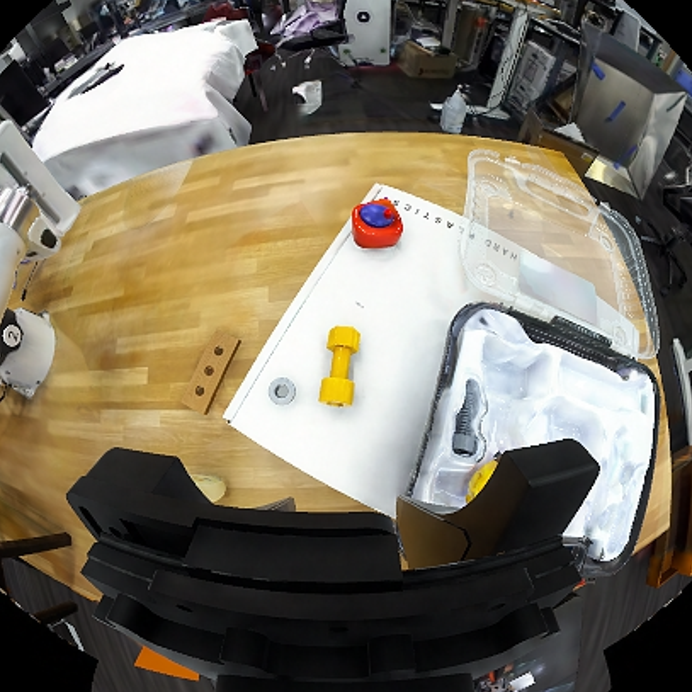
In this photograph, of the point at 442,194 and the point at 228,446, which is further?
the point at 442,194

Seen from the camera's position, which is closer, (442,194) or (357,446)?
(357,446)

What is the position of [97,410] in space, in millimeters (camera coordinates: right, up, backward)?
(-402, -108, -374)

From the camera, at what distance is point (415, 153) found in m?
0.515

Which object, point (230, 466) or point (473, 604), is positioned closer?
point (473, 604)

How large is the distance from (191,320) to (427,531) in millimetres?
428

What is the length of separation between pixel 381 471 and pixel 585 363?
21.5 centimetres

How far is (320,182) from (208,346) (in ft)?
1.117

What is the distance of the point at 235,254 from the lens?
0.448 m

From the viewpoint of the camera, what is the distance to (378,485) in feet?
0.803

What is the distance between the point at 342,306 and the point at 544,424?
0.718ft

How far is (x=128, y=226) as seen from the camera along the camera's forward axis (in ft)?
1.587

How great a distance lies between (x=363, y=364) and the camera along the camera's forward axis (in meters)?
0.278

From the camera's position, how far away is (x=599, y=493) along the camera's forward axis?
0.630ft

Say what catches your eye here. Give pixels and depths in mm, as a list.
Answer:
- clear tool case [514,218]: 333 mm
- grey toy screw [465,439]: 198 mm
- yellow toy bolt [349,339]: 259 mm
- brown wooden block [199,374]: 379 mm

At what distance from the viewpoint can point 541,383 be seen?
226mm

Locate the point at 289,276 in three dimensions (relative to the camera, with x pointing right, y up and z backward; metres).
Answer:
(-0.082, 0.102, -0.433)

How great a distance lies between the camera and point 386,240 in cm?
29.8
